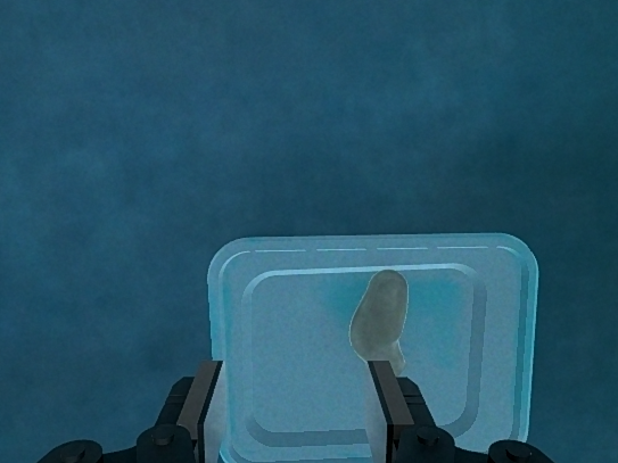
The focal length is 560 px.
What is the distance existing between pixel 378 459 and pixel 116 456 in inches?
2.59

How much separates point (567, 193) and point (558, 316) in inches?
2.28

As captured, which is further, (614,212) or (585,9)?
(614,212)

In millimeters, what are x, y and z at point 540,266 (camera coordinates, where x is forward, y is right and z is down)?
(257, 105, 16)

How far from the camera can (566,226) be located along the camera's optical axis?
0.25 m

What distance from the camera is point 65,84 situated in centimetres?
22.8

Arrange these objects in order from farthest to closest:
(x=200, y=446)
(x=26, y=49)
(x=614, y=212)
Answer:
(x=614, y=212), (x=26, y=49), (x=200, y=446)

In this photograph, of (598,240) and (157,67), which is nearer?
(157,67)

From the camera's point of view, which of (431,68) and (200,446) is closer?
(200,446)

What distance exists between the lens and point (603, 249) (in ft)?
0.84

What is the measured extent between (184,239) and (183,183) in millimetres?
25

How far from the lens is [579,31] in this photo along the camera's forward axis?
23.3cm

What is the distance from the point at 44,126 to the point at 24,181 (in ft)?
0.08

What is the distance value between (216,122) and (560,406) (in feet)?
0.69

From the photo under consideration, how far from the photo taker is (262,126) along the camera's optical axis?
236 millimetres

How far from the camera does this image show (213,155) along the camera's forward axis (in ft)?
0.78

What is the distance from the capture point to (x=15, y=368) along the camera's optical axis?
0.840ft

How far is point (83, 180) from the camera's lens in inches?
9.36

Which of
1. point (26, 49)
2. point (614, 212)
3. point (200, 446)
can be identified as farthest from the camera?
point (614, 212)

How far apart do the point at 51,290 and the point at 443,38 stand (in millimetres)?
203

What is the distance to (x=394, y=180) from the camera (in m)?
0.24

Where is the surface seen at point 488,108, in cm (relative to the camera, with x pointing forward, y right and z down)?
(23.9, 7.7, -5.3)

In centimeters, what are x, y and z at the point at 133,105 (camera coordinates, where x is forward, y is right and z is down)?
(23.2, -7.4, -5.3)
